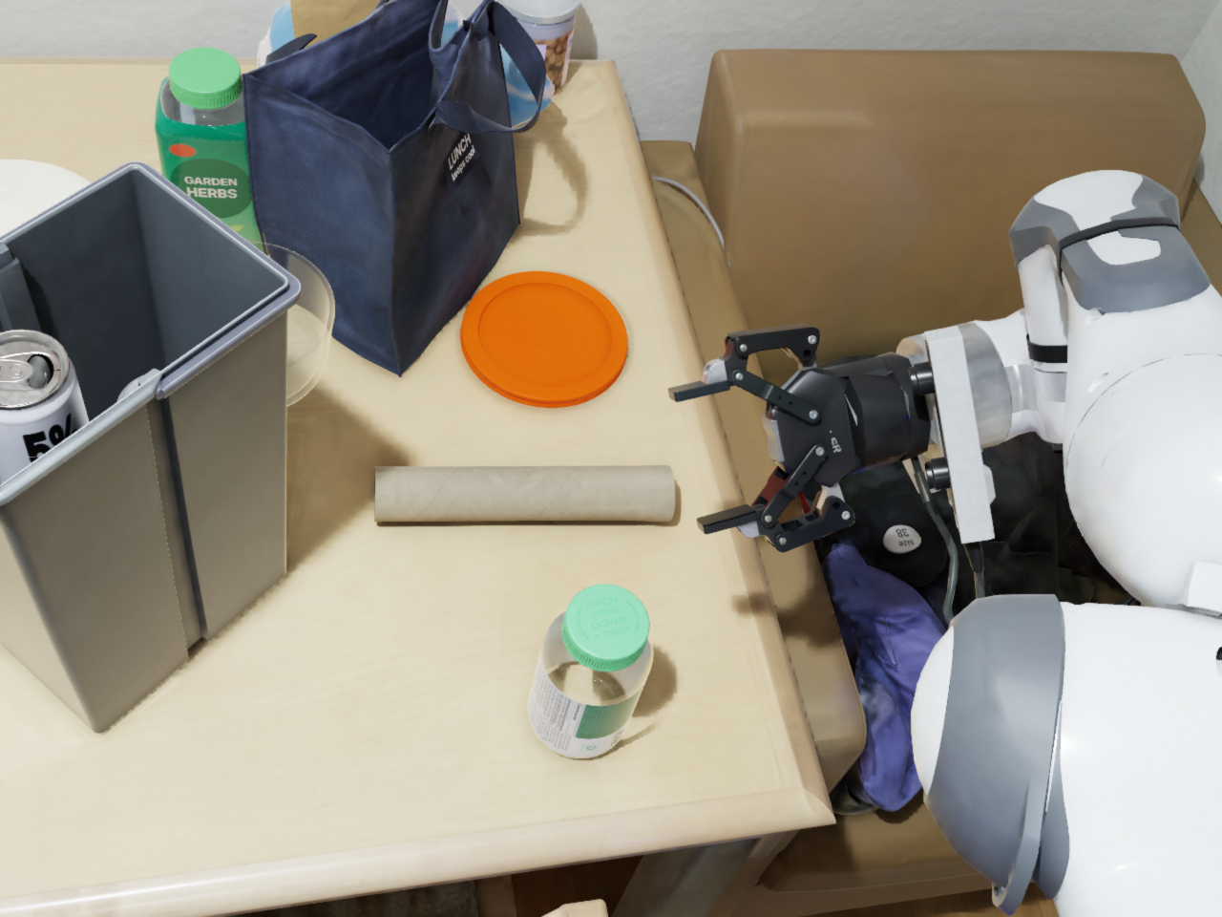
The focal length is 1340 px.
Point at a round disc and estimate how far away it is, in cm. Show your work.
Pixel: (580, 341)
Endpoints: (460, 339), (627, 339)
Size in the image = 627 − 460 = 167 px
Physical size ≈ 15.7 cm
Distance from the camera = focal length × physical size ÷ size in the image = 1340 × 15.7 ÷ 167 = 126.0 cm
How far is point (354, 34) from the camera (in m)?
1.12
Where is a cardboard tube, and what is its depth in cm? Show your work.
Pixel: (497, 501)
Endpoints: (374, 493), (674, 493)
Size in the image = 674 − 374 = 300 px
Physical size ≈ 25.1 cm
Distance from the camera = focal length × physical size ÷ size in the image = 1340 × 25.1 ÷ 300 = 112.1 cm
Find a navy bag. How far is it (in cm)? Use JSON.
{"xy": [387, 177], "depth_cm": 104.5}
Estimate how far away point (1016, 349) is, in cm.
89.6
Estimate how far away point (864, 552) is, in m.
1.41
